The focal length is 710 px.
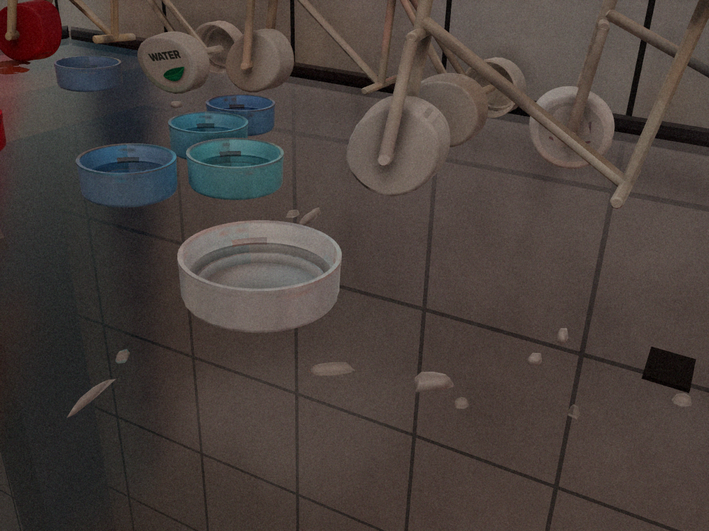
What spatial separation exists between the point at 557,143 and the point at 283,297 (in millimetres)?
163

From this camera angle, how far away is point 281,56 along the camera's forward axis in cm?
36.0

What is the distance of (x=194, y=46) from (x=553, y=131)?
0.669 ft

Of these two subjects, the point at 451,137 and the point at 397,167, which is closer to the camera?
the point at 397,167

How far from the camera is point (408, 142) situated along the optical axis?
0.785ft

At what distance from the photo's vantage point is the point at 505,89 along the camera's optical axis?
22.7cm

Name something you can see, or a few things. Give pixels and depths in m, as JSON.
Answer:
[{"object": "upturned white bottle cap", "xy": [298, 265], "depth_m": 0.190}, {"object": "blue bottle cap", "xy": [74, 74], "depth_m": 0.348}, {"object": "turquoise cap", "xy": [209, 166], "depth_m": 0.229}]

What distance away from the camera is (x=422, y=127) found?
9.35 inches

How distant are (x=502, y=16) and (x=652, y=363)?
253 mm

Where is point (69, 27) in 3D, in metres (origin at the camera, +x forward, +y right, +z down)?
(0.511, -0.206, -0.173)

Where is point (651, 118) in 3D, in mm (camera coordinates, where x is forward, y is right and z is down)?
(212, 89, -44)

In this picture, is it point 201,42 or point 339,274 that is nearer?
point 339,274

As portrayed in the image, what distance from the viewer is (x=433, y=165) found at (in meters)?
0.240

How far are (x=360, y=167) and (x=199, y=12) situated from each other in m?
0.264

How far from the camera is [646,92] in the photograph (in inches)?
13.55

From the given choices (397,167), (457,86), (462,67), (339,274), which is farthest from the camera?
(462,67)

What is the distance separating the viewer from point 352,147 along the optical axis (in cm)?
24.5

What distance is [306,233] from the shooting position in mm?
189
